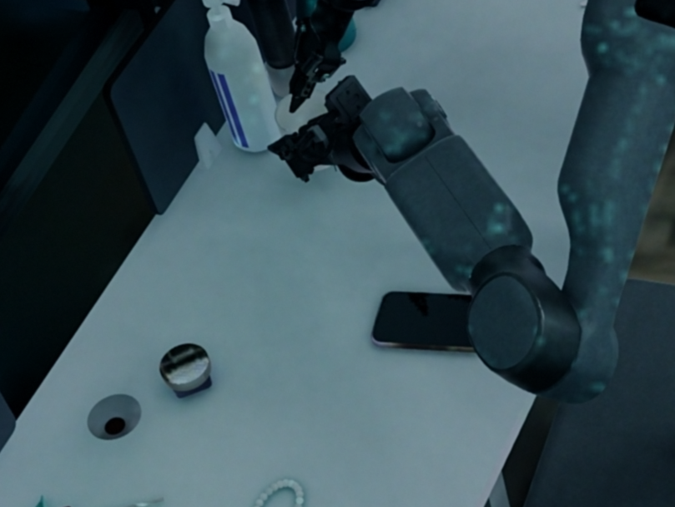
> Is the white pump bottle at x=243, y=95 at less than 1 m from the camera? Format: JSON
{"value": false}
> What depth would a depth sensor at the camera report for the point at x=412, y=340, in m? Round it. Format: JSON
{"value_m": 2.1}
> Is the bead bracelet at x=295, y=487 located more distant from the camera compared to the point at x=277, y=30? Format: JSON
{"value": false}
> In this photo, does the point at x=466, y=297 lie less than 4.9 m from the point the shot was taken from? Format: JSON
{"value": true}
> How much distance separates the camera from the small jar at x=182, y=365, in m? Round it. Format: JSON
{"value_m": 2.1}
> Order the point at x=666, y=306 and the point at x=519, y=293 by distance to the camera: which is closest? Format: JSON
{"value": "point at x=519, y=293"}
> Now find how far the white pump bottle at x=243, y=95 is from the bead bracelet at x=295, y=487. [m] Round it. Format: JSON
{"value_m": 0.6}
